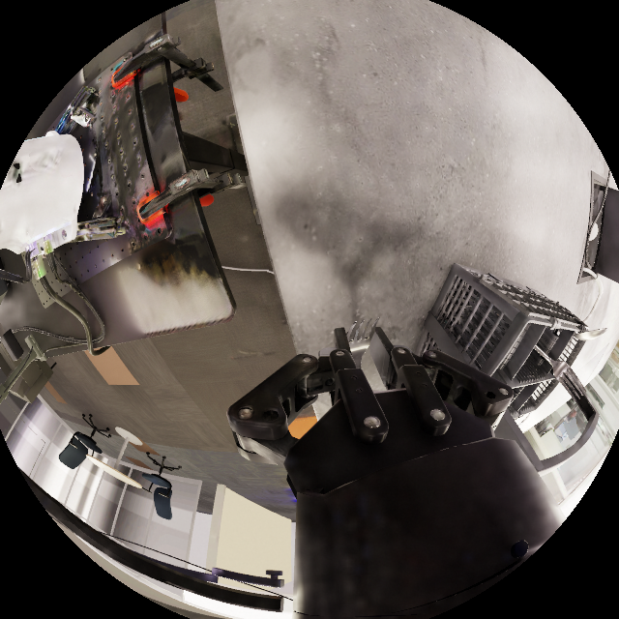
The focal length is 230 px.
Along the camera's viewing axis, the silver fork at pixel (355,345) is seventeen centimetres out.
The point at (318,445) and the silver fork at pixel (355,345) sit about eleven centimetres from each other.
The polished fork at pixel (558,372) and the point at (419,324) sit about twenty-one centimetres from each other.
Along the optical axis, the point at (203,325) is offset behind the polished fork at pixel (558,372) by seventeen centimetres.
The range from the camera to the point at (221,199) is one hundred one centimetres.
Looking through the camera, the point at (419,324) is about twenty-five centimetres away.
From where the picture was taken, the point at (234,307) is about thirty-one centimetres away.
The distance from the camera to the point at (456,208) comes out to eighteen centimetres.
